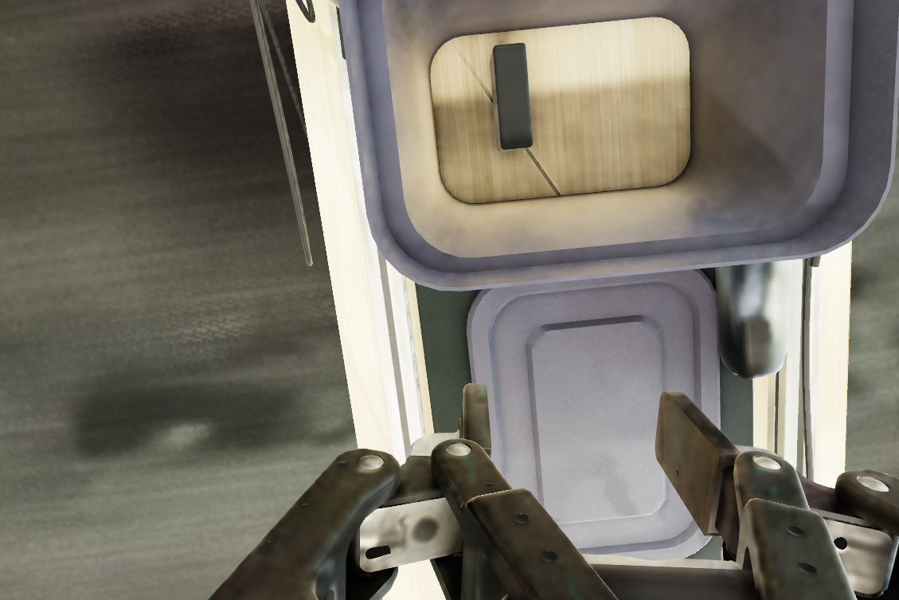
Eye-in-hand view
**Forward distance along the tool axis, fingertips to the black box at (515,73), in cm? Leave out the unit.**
38.6

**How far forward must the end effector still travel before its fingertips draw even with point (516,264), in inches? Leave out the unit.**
10.6

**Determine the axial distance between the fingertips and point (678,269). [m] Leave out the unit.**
0.232

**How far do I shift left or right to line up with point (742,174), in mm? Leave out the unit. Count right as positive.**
227

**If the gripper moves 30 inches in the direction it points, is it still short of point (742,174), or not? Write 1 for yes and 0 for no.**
0

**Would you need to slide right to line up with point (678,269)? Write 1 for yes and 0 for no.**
1

